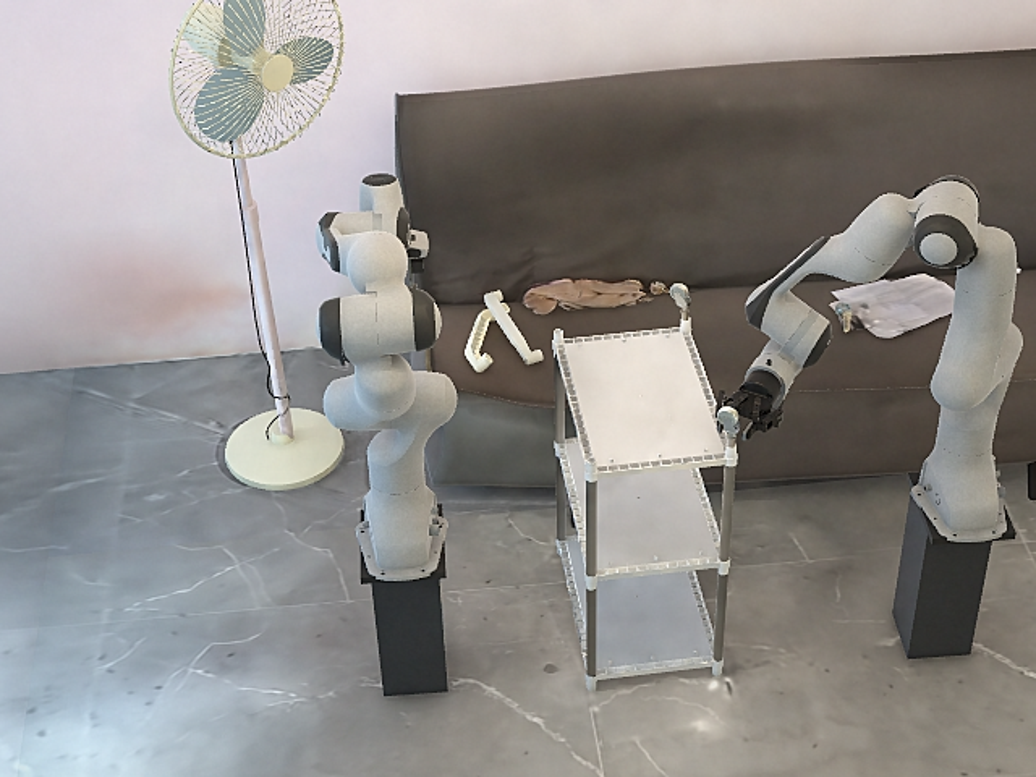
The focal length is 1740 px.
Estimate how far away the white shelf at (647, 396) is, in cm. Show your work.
Real span ≈ 29.3 cm
Edges: (569, 406), (710, 389)
Span in pixels = sqrt((710 - 569)^2 + (406 - 389)^2) = 142 px
Distance = focal length * real span / span in pixels = 1740 * 29.3 / 142 = 359.0 cm
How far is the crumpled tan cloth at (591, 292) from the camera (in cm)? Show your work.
Real span ≈ 31.2 cm
Edges: (522, 299), (644, 287)
Span in pixels = sqrt((644 - 522)^2 + (299 - 287)^2) = 123 px
Distance = focal length * real span / span in pixels = 1740 * 31.2 / 123 = 441.4 cm
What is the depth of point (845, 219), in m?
4.39
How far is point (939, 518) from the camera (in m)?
3.55
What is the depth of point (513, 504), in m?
4.26
